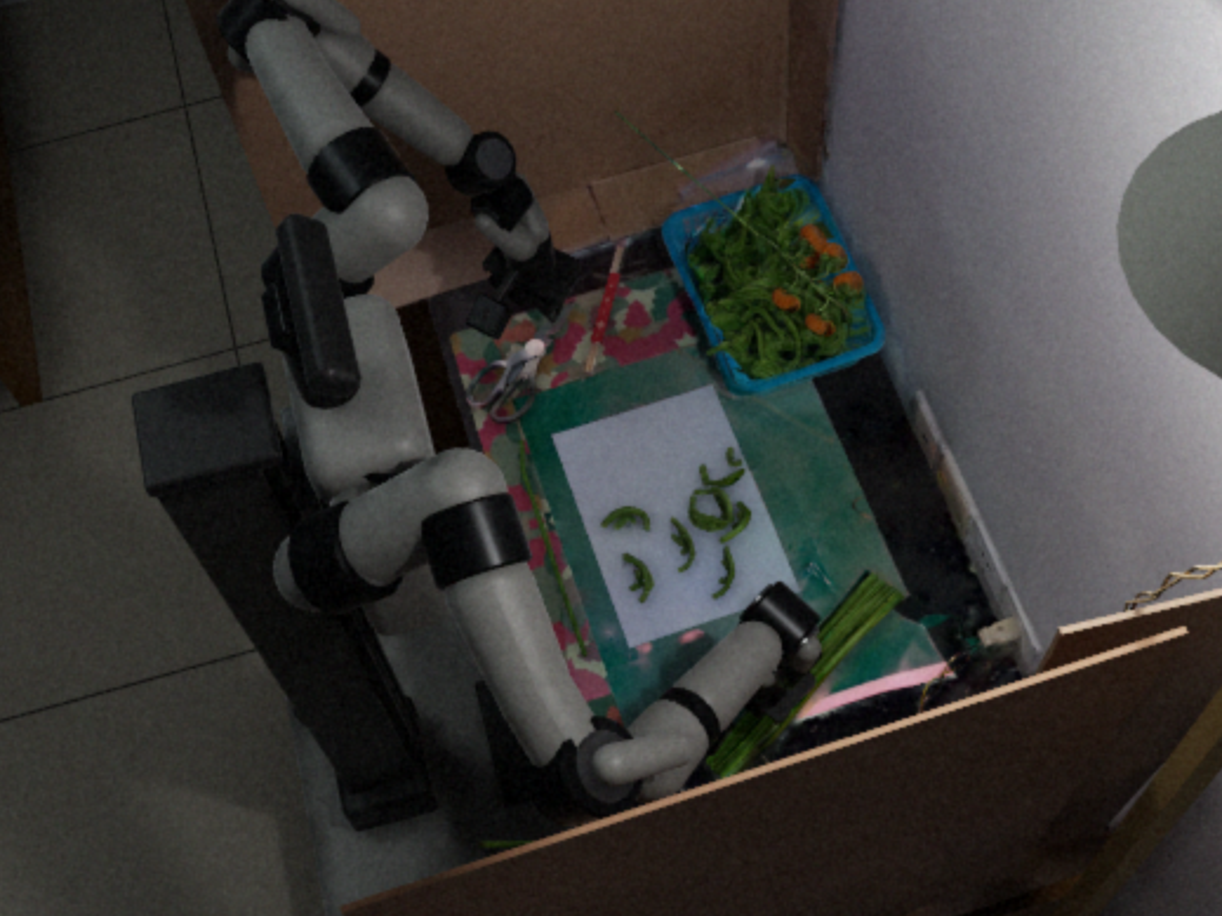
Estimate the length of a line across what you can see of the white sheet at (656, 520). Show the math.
Physical span ≈ 21.2 cm
Edges: (591, 544), (755, 484)
Span in pixels = √((755 − 591)² + (544 − 484)²) = 175 px
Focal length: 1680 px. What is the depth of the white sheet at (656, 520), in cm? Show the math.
Distance from the camera = focal length × physical span / span in pixels = 1680 × 21.2 / 175 = 203.5 cm
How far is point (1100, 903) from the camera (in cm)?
140.3
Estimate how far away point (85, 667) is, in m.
2.811
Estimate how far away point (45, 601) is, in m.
2.875
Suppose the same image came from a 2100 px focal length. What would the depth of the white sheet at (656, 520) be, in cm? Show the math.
Distance from the camera = focal length × physical span / span in pixels = 2100 × 21.2 / 175 = 254.4 cm
